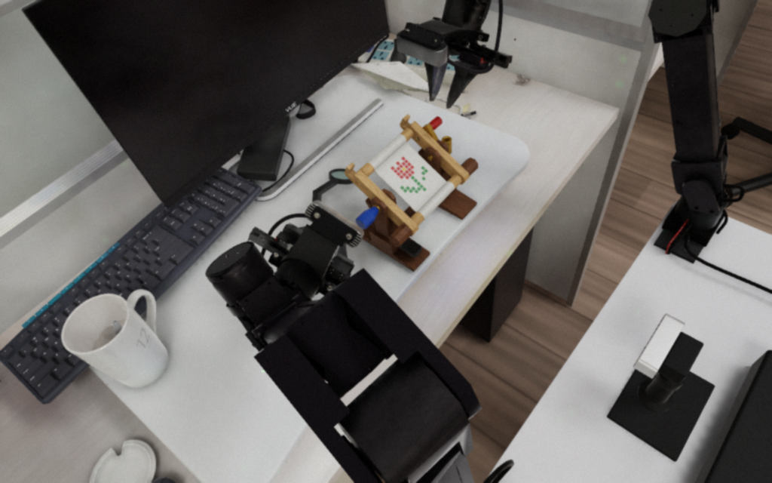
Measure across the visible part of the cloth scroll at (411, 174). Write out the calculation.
Real span ≈ 11.4 cm
Edges: (384, 148), (440, 202)
Apparent span = √((440 - 384)² + (202 - 148)²) = 78 px
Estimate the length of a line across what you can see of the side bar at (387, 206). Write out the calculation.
Real span ≈ 13.2 cm
Edges: (346, 166), (415, 232)
Apparent span = √((415 - 346)² + (232 - 166)²) = 95 px
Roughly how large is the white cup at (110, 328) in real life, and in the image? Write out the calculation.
Real span ≈ 12.3 cm
Edges: (102, 294), (123, 383)
Apparent span = √((123 - 102)² + (383 - 294)²) = 91 px
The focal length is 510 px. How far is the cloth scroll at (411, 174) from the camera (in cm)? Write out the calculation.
Depth = focal length · real span / apparent span = 510 · 11.4 / 78 = 74.5 cm
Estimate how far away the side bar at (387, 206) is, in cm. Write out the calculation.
Depth = focal length · real span / apparent span = 510 · 13.2 / 95 = 70.9 cm
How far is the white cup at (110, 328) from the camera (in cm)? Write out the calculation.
Depth = focal length · real span / apparent span = 510 · 12.3 / 91 = 68.9 cm
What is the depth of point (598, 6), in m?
0.916
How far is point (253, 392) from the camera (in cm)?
68.4
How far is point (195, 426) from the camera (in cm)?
66.5
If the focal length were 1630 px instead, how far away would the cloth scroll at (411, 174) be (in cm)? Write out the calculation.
Depth = focal length · real span / apparent span = 1630 · 11.4 / 78 = 238.2 cm
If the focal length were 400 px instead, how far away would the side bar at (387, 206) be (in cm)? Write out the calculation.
Depth = focal length · real span / apparent span = 400 · 13.2 / 95 = 55.6 cm
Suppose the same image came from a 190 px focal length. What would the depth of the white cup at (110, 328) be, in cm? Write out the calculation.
Depth = focal length · real span / apparent span = 190 · 12.3 / 91 = 25.7 cm
